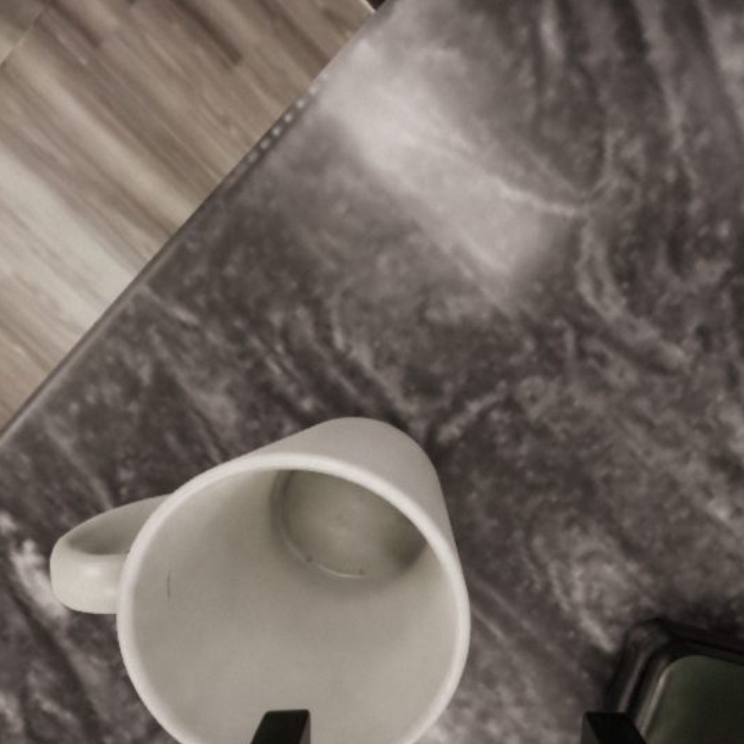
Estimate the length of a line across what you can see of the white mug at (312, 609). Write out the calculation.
Actual span ≈ 8.2 cm
Endpoints: (133, 684), (457, 550)
Apparent span = √((457 - 133)² + (684 - 550)²) = 351 px
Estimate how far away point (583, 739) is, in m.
0.066
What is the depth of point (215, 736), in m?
0.099
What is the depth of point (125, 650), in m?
0.093
